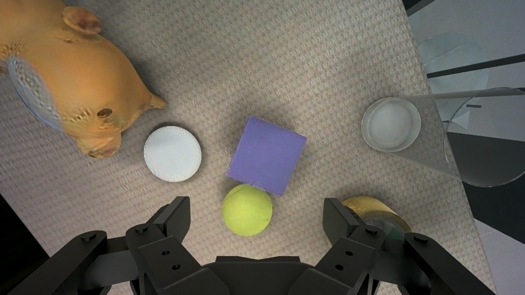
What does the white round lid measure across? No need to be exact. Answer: Best guess: 0.08 m.
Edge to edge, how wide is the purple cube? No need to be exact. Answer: I'd say 0.07 m.
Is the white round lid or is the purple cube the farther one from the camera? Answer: The white round lid is deeper.
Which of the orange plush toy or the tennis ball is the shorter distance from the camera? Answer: The orange plush toy.
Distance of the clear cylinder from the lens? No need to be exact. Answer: I'd estimate 0.23 m.
